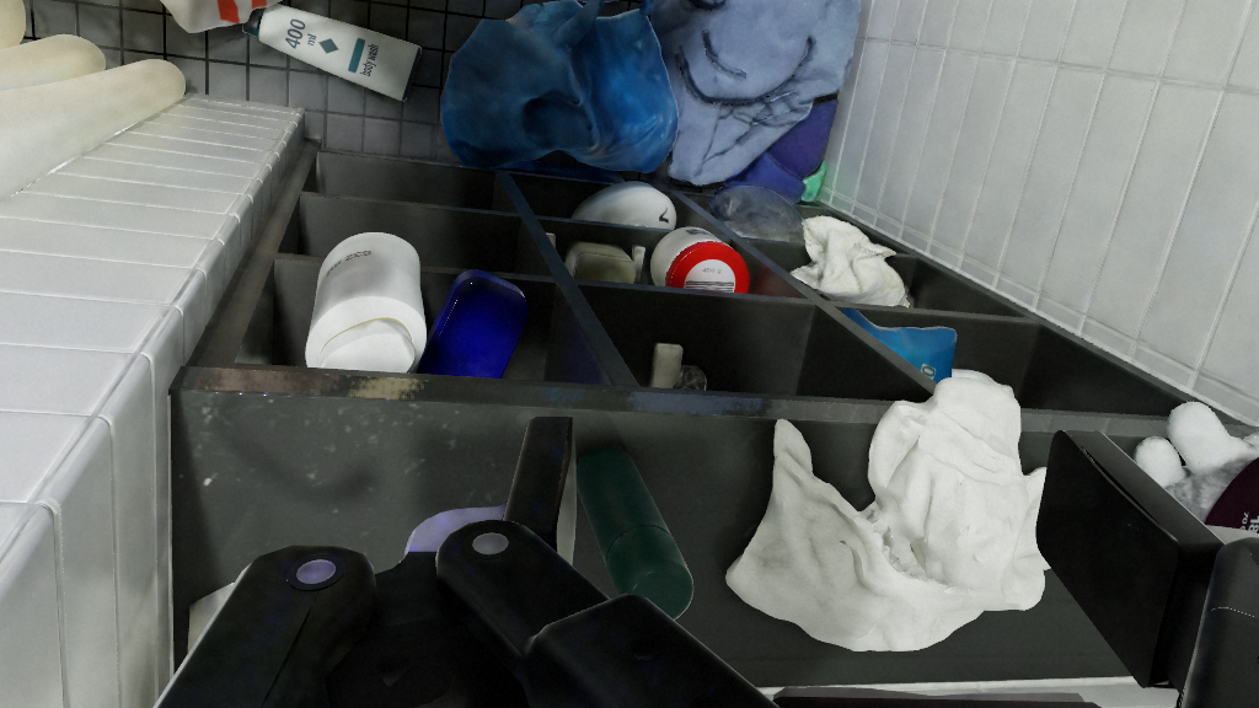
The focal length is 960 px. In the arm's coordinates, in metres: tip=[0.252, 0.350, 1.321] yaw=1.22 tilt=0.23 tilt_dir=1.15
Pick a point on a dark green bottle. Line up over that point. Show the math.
Dark green bottle: at (609, 510)
Spot straight below the gripper: (437, 33)
Error right in the image: about 0.036 m
Error up in the image: about -0.195 m
Image right, in the arm's axes = (cos(yaw), sin(yaw)) = (cos(1.22), sin(1.22)) = (0.344, 0.939)
Image up, in the arm's axes = (-sin(yaw), cos(yaw)) = (-0.939, 0.344)
Move = error right * image right + error up * image up = 0.036 * (0.344, 0.939) + (-0.195) * (-0.939, 0.344) = (0.195, -0.033) m
Goal = tip + move = (0.252, 0.350) + (0.195, -0.033) = (0.447, 0.317) m
Length of the move = sqrt(0.195^2 + (-0.033)^2) = 0.198 m
Lined up to begin with (within 0.02 m)? 0.198 >= 0.02, so no
